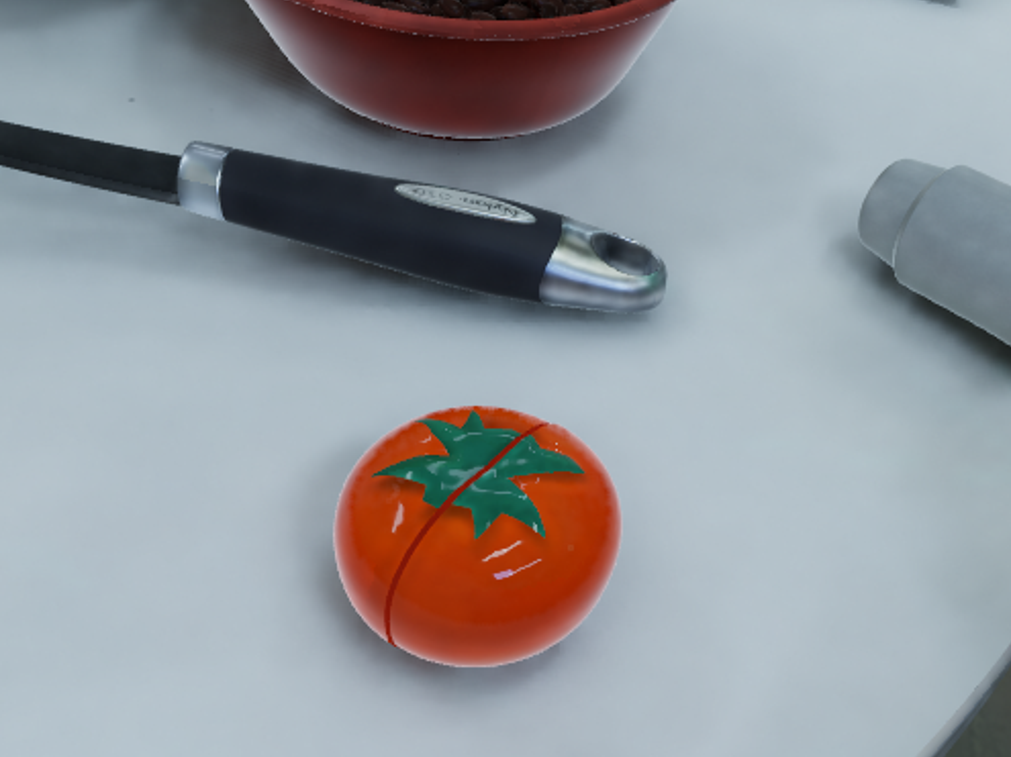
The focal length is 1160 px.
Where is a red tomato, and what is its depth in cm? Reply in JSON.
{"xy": [456, 582], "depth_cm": 21.5}
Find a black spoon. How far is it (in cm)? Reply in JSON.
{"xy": [403, 213], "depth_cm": 30.5}
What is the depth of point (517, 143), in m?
0.379
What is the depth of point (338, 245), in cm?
30.7
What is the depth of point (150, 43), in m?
0.387
